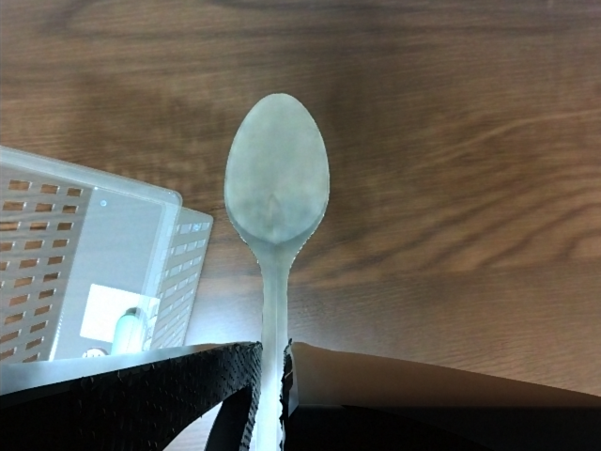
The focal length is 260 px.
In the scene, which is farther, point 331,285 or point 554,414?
point 331,285

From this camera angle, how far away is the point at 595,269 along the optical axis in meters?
0.216

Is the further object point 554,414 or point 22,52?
point 22,52

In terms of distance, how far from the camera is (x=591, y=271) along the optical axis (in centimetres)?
21.6

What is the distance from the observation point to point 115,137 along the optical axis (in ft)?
0.712

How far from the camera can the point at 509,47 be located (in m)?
0.216

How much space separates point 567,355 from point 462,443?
11.72 inches

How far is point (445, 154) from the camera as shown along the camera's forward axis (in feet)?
0.710

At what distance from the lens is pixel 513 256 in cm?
21.6

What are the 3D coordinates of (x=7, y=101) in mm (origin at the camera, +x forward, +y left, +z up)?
(217, 249, 106)

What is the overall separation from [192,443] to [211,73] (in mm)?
315

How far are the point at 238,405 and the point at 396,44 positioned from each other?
268mm

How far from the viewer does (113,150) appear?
0.217m

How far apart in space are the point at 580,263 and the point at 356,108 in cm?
23.1

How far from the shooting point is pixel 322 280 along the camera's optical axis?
21.7 centimetres

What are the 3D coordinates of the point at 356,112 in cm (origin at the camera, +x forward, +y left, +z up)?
(21.6, -4.7, 9.6)

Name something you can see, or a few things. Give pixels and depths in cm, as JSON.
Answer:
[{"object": "translucent white basket", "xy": [146, 258], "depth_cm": 21.5}, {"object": "white spoon", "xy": [288, 149], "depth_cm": 8.4}]
